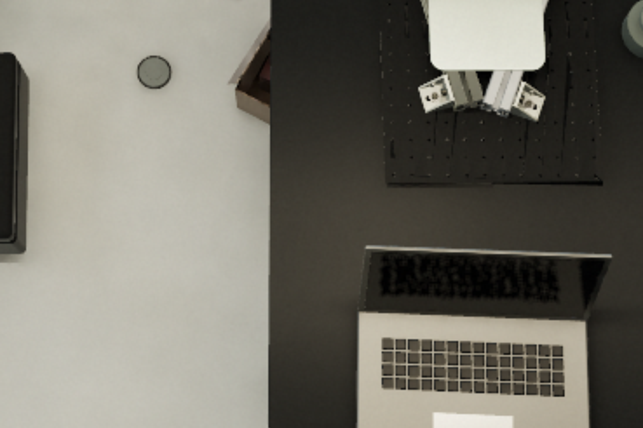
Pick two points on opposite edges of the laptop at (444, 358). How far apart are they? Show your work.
Physical size ≈ 31.0 cm
Opposite edges: (357, 354), (588, 366)
Size in pixels = √((588 - 357)² + (366 - 354)²) = 231 px
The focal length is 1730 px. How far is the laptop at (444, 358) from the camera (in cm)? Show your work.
Depth = focal length · physical size / size in pixels = 1730 · 31.0 / 231 = 232.2 cm
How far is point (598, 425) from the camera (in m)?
2.33
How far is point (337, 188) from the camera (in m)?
2.46
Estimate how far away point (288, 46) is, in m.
2.54
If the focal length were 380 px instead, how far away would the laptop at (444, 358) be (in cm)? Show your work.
Depth = focal length · physical size / size in pixels = 380 · 31.0 / 231 = 51.0 cm
